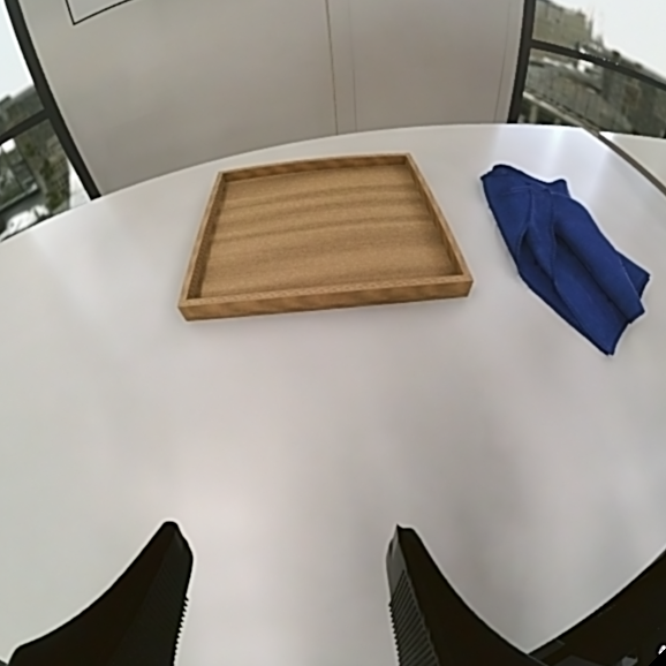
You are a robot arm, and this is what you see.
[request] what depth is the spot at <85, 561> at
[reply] 19.2 centimeters
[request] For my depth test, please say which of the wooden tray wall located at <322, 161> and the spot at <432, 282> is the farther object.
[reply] the wooden tray wall located at <322, 161>
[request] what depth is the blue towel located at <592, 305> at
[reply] 30.5 centimeters
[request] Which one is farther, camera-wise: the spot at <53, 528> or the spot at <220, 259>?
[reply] the spot at <220, 259>
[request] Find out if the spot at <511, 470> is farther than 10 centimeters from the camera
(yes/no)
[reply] yes
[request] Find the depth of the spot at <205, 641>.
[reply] 16.8 centimeters
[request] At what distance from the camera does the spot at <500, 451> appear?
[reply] 24.3 centimeters
